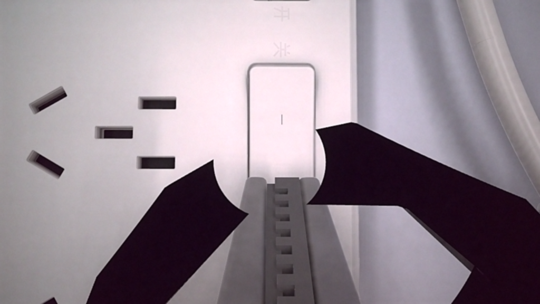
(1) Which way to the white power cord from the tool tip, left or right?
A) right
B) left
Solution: A)
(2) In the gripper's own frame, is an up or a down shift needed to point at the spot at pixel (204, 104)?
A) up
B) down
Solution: A)
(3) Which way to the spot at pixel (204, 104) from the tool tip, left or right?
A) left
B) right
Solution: A)
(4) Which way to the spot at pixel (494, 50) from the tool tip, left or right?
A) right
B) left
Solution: A)
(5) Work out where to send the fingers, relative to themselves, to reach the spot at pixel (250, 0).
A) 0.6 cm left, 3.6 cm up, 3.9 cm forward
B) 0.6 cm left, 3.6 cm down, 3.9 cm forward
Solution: A)
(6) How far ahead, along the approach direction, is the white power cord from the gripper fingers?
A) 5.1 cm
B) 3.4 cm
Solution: B)
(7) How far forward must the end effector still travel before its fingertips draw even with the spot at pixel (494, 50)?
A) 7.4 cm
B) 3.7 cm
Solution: B)
